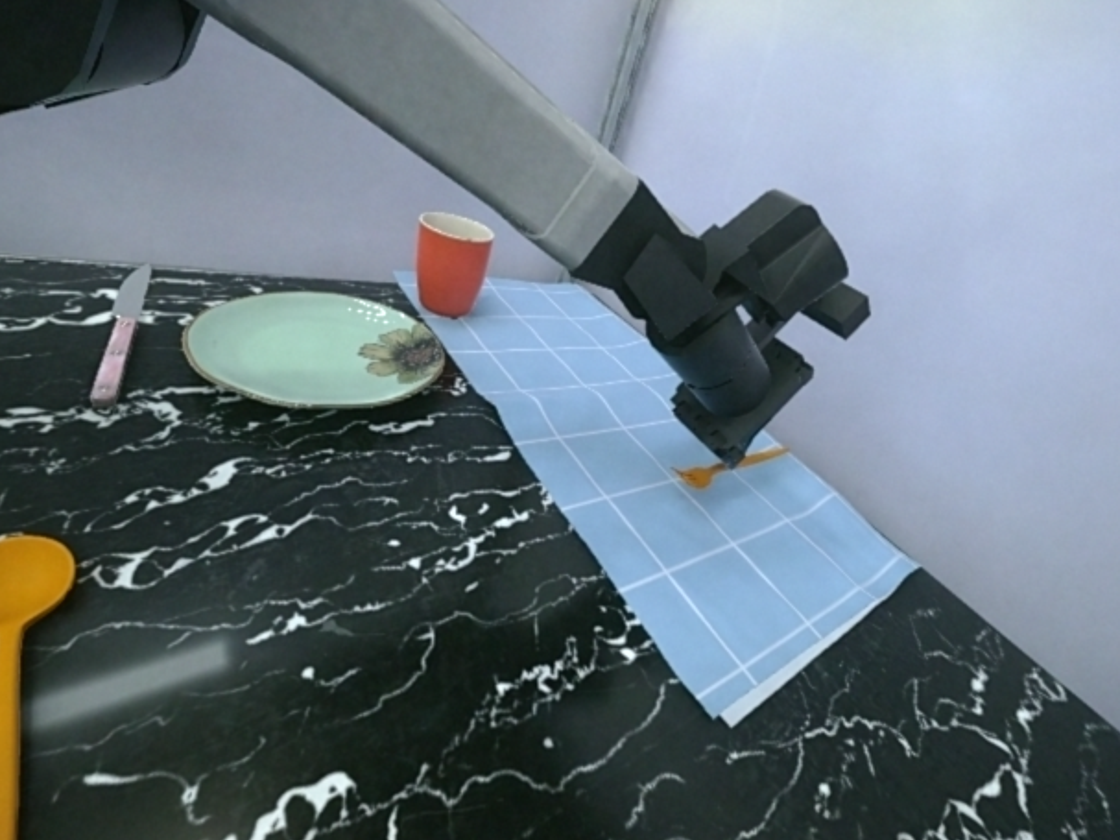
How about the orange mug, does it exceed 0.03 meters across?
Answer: yes
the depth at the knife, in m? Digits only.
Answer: 0.378
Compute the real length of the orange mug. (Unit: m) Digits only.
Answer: 0.124
